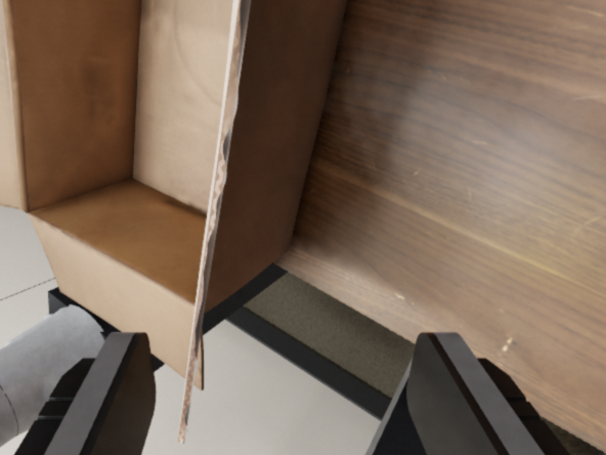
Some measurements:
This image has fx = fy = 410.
What distance is the point at column 540, row 3 from the camera at?
A: 0.269 m
B: 0.165 m
C: 0.101 m
A: 0.269 m
What distance is the point at column 473, row 189 from the camera at?
A: 0.076 m
B: 0.312 m
C: 0.633 m
D: 0.154 m
B: 0.312 m
What distance is the point at column 523, row 445 from the camera at?
A: 0.063 m
B: 0.107 m
C: 0.181 m
A: 0.063 m
What distance is the point at column 130, row 168 from the camera at?
A: 0.455 m
B: 0.142 m
C: 0.254 m
A: 0.455 m
What distance is the point at column 22, row 203 from the camera at?
A: 0.353 m
B: 0.110 m
C: 0.239 m
D: 0.162 m
A: 0.353 m
What distance is the point at column 61, row 327 from the camera at?
A: 0.545 m
B: 0.367 m
A: 0.545 m
If you measured straight from the point at column 130, row 168 to the point at column 124, row 47 with a ruler, what would you get?
A: 0.079 m
B: 0.201 m
C: 0.126 m
C: 0.126 m
